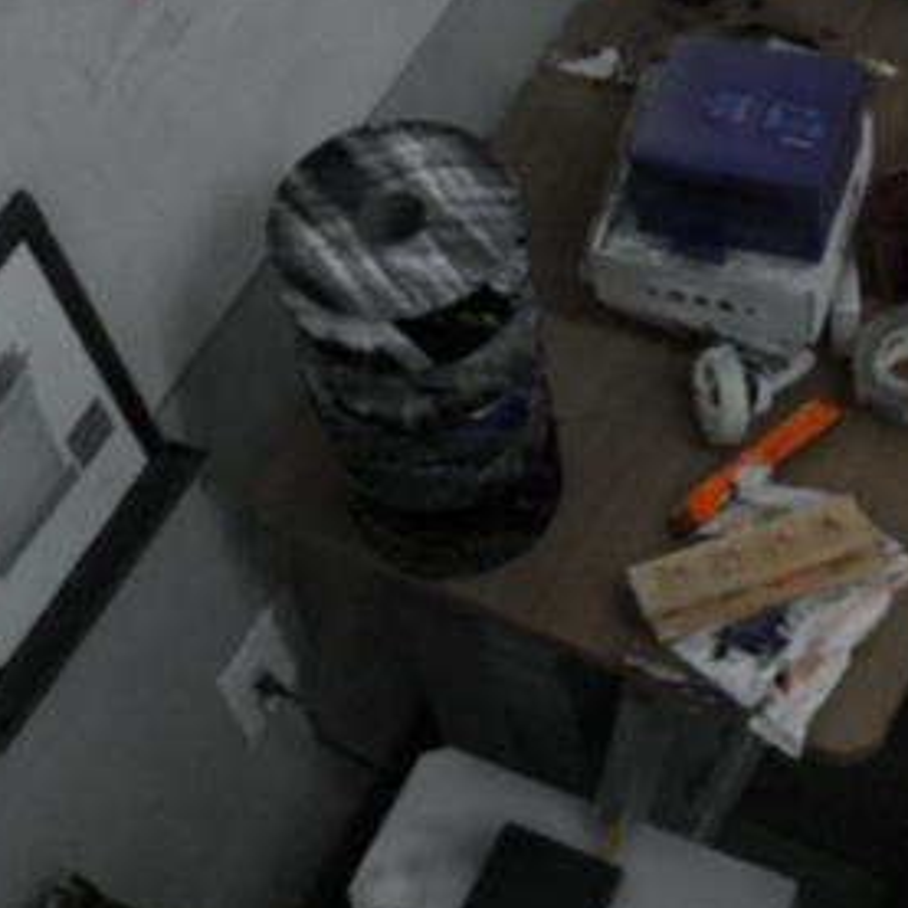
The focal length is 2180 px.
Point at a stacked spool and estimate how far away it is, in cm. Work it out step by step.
Position in the image: (358, 260)
Edge pixels: (369, 125), (430, 366)
Apparent size = sqrt((430 - 369)**2 + (366 - 125)**2) = 249 px
Real size ~ 20.7 cm
Distance = focal length * real size / apparent size = 2180 * 20.7 / 249 = 181.2 cm
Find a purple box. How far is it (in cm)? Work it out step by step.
Position in the image: (726, 185)
Edge pixels: (725, 265), (760, 46)
Apparent size = sqrt((760 - 725)**2 + (265 - 46)**2) = 222 px
Real size ~ 19.8 cm
Distance = focal length * real size / apparent size = 2180 * 19.8 / 222 = 194.4 cm
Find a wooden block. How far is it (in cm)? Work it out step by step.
Position in the image: (778, 555)
Edge pixels: (641, 609), (871, 532)
Apparent size = sqrt((871 - 641)**2 + (609 - 532)**2) = 243 px
Real size ~ 21.6 cm
Distance = focal length * real size / apparent size = 2180 * 21.6 / 243 = 193.8 cm
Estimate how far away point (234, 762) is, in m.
2.301
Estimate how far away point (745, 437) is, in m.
2.049
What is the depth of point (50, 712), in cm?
192.1
